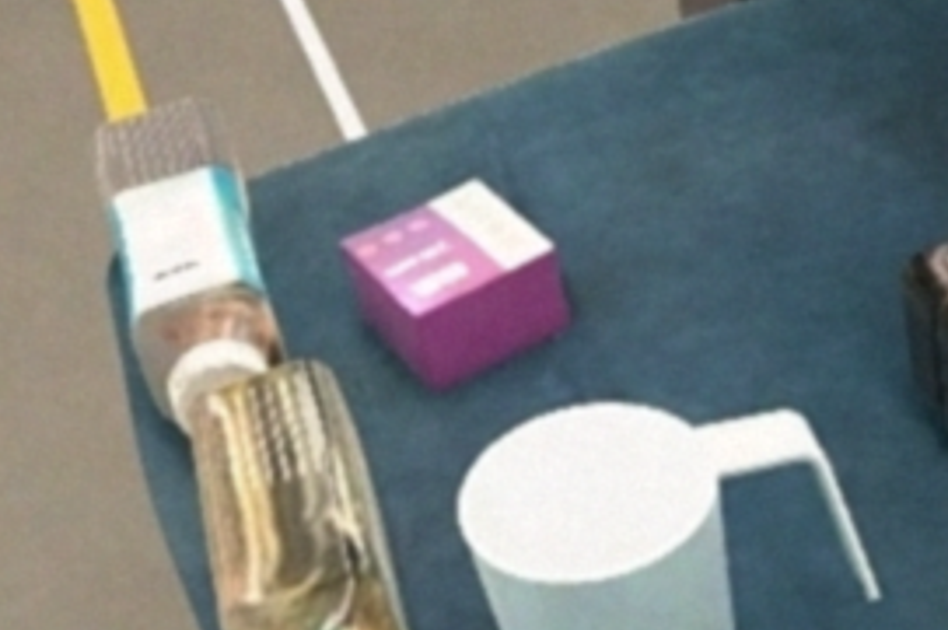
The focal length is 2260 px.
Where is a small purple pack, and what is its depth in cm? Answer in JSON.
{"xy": [474, 299], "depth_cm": 89.2}
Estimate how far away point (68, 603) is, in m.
1.978
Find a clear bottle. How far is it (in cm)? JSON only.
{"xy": [267, 463], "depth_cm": 80.1}
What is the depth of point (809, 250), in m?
0.926
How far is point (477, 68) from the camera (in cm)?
255.5
